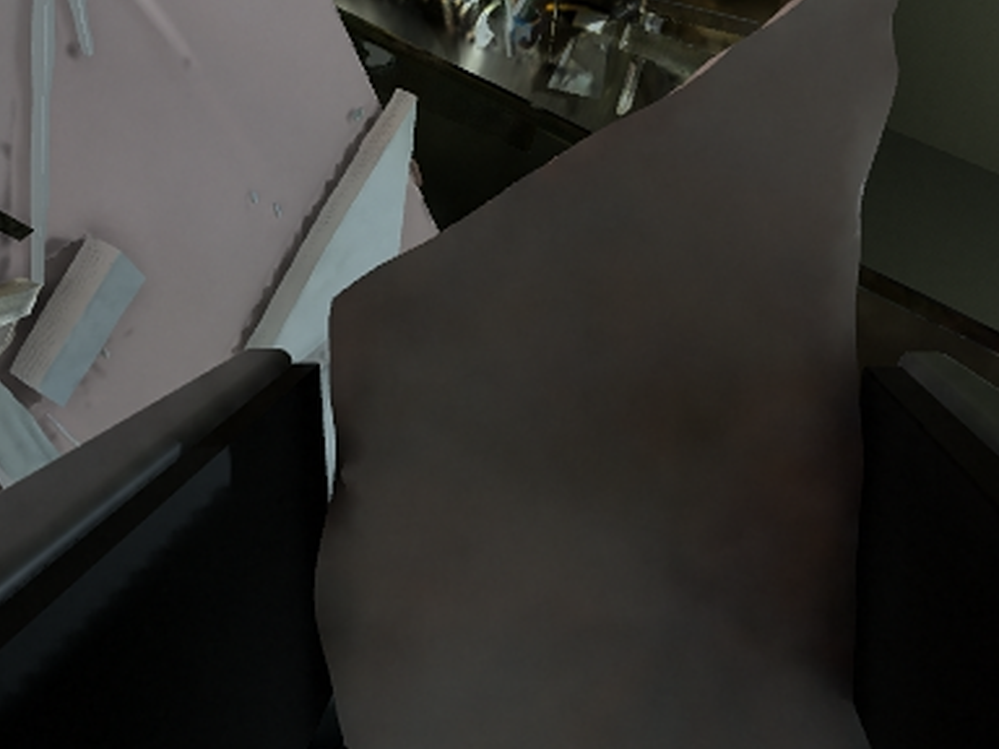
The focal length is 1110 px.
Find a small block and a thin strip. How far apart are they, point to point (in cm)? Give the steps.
Small block: at (115, 284), depth ≈ 38.8 cm
Thin strip: at (45, 45), depth ≈ 32.9 cm
Offset in the image plane ≈ 6.4 cm
Depth offset = 38.8 - 32.9 = 5.9 cm
Total distance = sqrt(offset in the image plane^2 + depth offset^2) = sqrt(6.4^2 + 5.9^2) = 8.7 cm
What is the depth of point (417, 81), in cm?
75.4
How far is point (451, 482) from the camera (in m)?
0.087
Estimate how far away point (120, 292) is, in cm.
39.3
